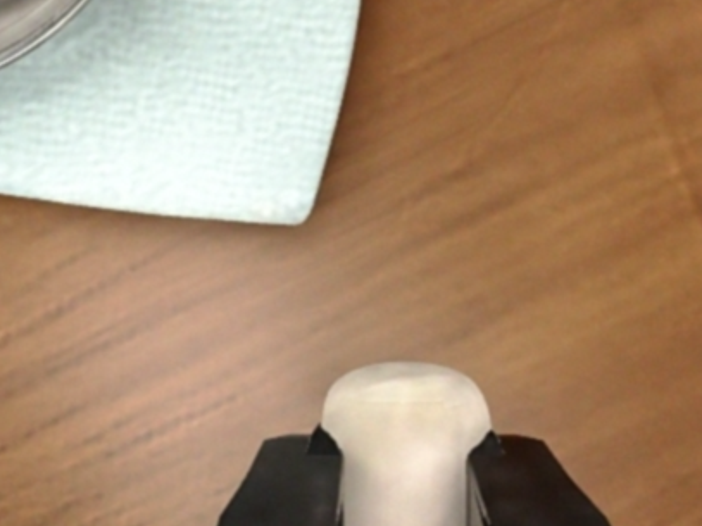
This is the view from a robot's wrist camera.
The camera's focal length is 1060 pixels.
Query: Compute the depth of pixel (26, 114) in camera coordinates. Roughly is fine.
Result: 19 cm
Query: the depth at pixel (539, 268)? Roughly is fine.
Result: 22 cm
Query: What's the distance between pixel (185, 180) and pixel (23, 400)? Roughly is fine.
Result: 6 cm
